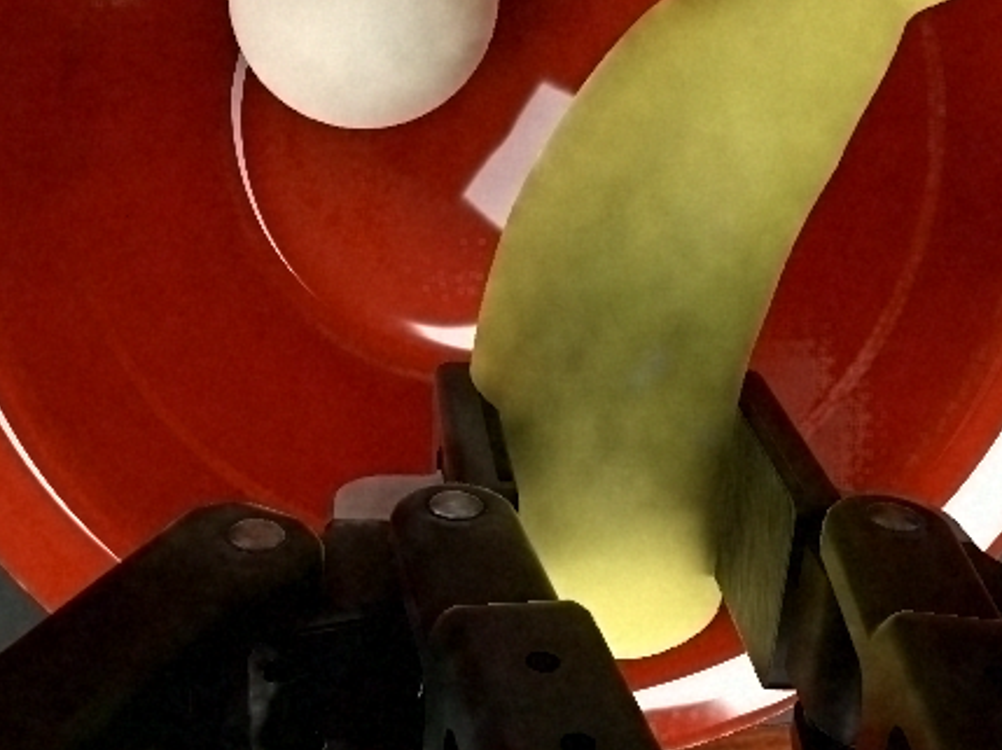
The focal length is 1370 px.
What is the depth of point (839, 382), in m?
0.207
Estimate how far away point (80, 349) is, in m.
0.199
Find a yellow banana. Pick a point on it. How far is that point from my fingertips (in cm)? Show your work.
Where the fingertips would meet: pixel (587, 434), depth ≈ 17.3 cm
Yellow banana: pixel (664, 302), depth ≈ 14.2 cm
Forward = object depth − fingertip depth = 14.2 − 17.3 = -3.1 cm
Right of the fingertips ≈ 0.4 cm
Down from the fingertips ≈ -1.9 cm
Distance = √(forward² + right² + down²) = √((-3.1)² + 0.4² + (-1.9)²) = 3.7 cm
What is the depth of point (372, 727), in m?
0.121
